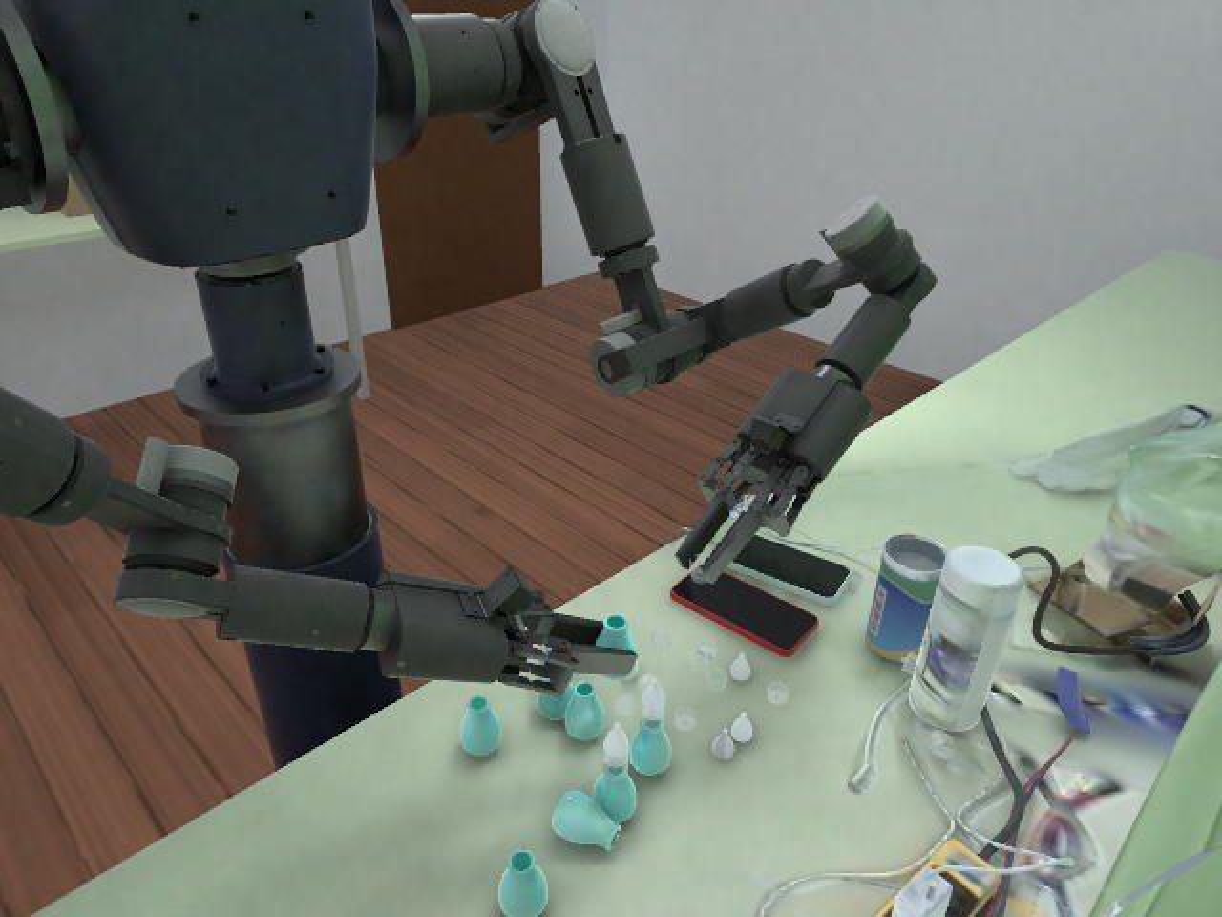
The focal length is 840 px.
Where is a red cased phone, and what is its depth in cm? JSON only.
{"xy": [783, 639], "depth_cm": 88.9}
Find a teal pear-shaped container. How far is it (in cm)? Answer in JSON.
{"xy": [590, 830], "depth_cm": 66.7}
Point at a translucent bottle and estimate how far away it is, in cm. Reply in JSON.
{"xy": [946, 654], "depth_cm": 75.8}
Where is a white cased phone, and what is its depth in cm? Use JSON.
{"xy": [764, 553], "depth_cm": 102.2}
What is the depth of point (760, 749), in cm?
77.3
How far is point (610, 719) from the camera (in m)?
0.80
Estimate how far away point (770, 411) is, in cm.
74.1
